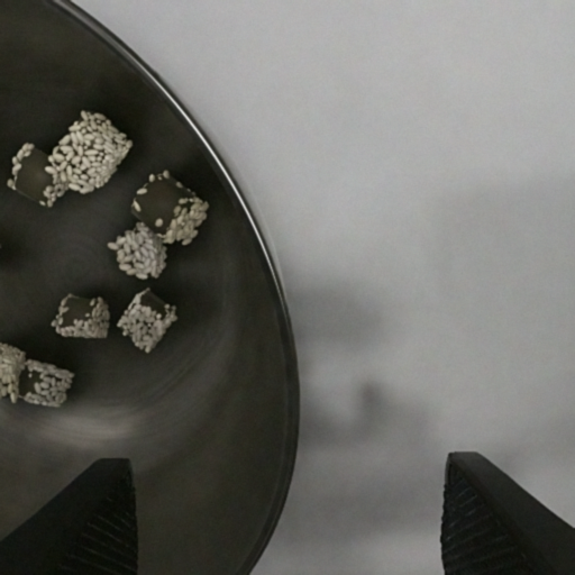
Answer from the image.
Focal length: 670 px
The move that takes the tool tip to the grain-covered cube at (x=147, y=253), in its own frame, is five centimetres left, one centimetre up and thirteen centimetres forward.
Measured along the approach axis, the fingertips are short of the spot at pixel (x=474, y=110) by thirteen centimetres.
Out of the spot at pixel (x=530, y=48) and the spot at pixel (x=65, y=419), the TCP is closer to the spot at pixel (x=530, y=48).
